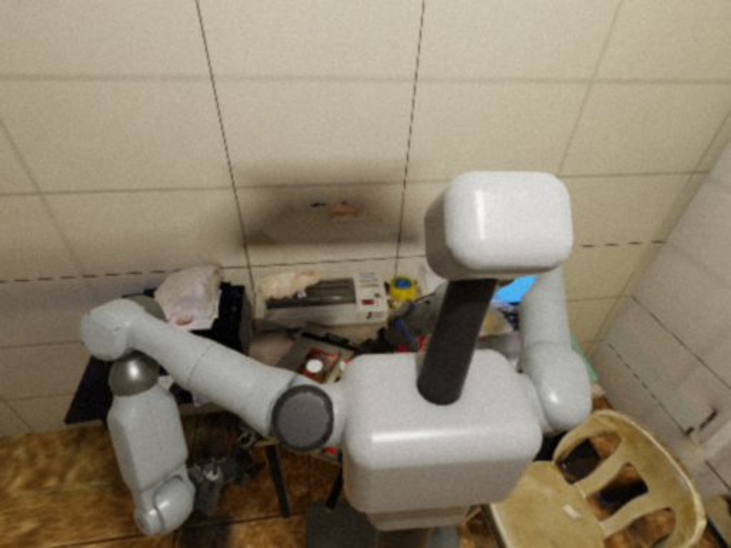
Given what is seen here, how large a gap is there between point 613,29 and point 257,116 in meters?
1.131

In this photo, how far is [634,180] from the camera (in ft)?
5.084

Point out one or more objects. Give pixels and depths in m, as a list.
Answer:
- cream cloth [296, 284]: 1.461 m
- laminator [353, 298]: 1.497 m
- crumpled plastic wrapping [197, 303]: 1.284 m

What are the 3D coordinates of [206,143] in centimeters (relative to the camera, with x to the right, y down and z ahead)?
(-50.4, -41.4, 120.9)

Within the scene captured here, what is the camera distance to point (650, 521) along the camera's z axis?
171.3cm

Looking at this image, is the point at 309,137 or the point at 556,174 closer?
the point at 309,137

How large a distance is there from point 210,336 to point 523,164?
1.281 metres

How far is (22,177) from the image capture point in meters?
1.190

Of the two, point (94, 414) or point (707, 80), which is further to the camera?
point (707, 80)

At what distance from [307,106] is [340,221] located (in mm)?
432

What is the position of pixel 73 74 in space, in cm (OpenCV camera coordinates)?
(-80.0, -54.6, 104.7)

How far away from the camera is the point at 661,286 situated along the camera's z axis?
182.9 cm

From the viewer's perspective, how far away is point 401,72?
1.164 meters

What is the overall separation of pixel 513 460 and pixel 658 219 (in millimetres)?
1659

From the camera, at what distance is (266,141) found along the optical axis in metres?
1.233

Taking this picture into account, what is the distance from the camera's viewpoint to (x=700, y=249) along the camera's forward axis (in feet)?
5.385

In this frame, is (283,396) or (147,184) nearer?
(283,396)

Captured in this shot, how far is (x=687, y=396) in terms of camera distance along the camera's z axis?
174.0cm
